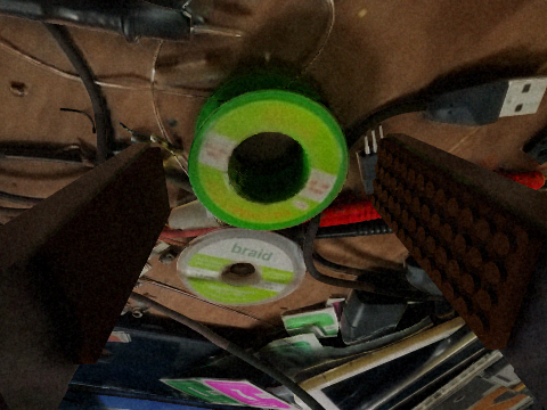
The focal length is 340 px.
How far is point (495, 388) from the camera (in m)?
0.163
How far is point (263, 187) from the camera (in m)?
0.116
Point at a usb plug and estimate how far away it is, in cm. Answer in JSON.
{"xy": [481, 107], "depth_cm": 10.5}
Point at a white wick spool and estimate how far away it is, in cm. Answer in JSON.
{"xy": [205, 279], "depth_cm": 14.6}
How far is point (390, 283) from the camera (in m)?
0.162
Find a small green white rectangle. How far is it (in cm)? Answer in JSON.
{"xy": [309, 321], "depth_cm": 17.5}
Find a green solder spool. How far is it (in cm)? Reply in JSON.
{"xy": [307, 120], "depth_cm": 9.2}
